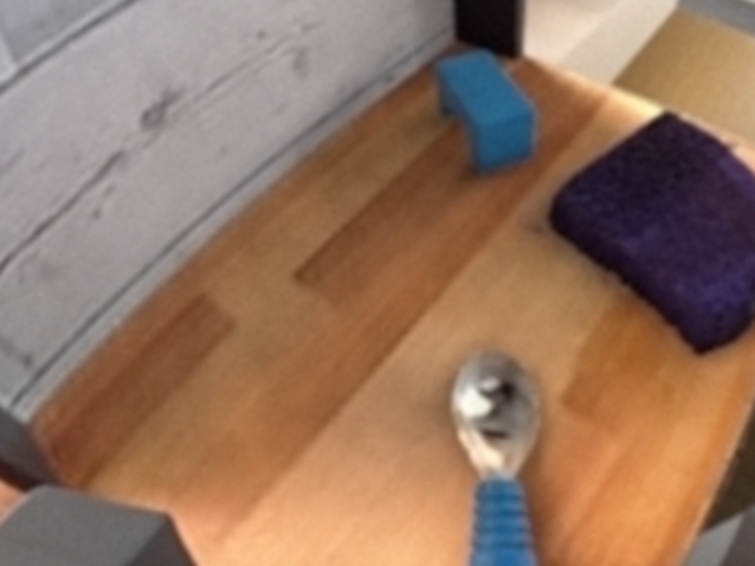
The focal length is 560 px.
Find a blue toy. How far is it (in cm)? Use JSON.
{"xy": [490, 134], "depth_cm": 25.5}
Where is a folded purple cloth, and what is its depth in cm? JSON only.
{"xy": [693, 212], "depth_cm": 23.9}
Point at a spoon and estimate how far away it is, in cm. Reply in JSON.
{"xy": [485, 416], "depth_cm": 19.2}
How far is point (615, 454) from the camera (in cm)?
18.2
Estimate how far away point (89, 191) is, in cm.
18.2
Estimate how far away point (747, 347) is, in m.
0.206
